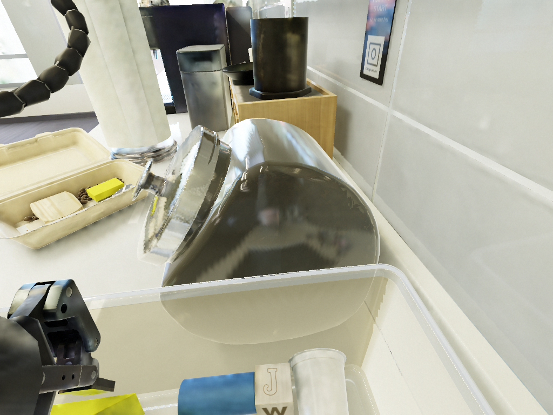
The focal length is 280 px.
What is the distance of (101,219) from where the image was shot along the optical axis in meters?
0.48

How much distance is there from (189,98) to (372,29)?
0.64 meters

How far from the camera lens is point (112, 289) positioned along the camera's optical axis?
352 mm

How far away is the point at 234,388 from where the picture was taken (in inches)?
8.48

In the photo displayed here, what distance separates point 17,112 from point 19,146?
1.946 ft

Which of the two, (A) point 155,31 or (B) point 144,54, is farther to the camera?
(A) point 155,31

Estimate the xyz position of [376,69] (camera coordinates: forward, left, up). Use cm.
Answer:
(26.1, -9.5, 13.0)

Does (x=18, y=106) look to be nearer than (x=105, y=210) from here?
Yes

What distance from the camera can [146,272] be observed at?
0.37 meters

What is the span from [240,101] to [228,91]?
645 millimetres

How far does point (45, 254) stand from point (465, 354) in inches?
20.49

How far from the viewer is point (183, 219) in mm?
193

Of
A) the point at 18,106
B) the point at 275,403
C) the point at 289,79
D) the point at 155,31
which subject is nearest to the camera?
the point at 18,106

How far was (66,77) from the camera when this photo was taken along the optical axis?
0.15 metres

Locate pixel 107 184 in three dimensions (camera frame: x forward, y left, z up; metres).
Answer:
(0.543, 0.332, 0.045)

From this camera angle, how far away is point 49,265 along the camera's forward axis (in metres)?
0.39

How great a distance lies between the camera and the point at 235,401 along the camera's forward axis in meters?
0.21
